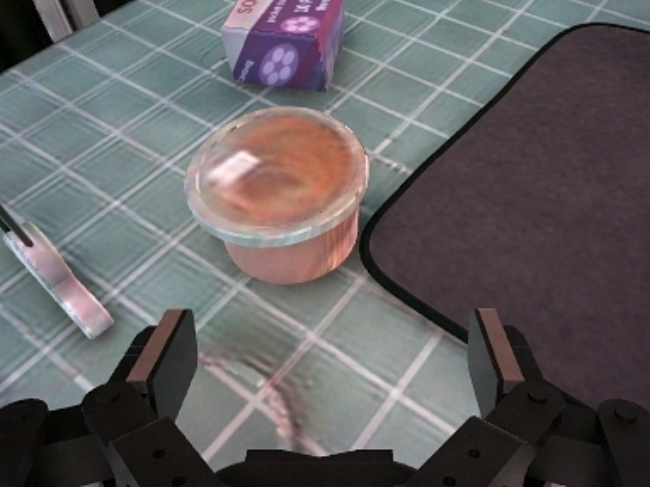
Prompt: Does the purple box seen at (291, 53) lie on the left-hand or right-hand side of the gripper? Tell me briefly.
Response: Looks like left.

Prompt: Does point (104, 361) lie on the left-hand or right-hand side of the gripper? Tell me briefly.
Response: Looks like left.

Prompt: Does point (177, 176) lie on the left-hand or right-hand side of the gripper? Tell me briefly.
Response: Looks like left.

Prompt: What advance is still needed to bring the fingertips level with the purple box seen at (291, 53)? Tell me briefly.
Response: Approx. 22.3 centimetres.

Prompt: Does the TCP fall short of point (177, 176) after 20 centimetres along its heading?
Response: no

Prompt: how far forward must the claw go to be level with point (104, 361)
Tell me briefly.
Response: Around 6.4 centimetres to go.

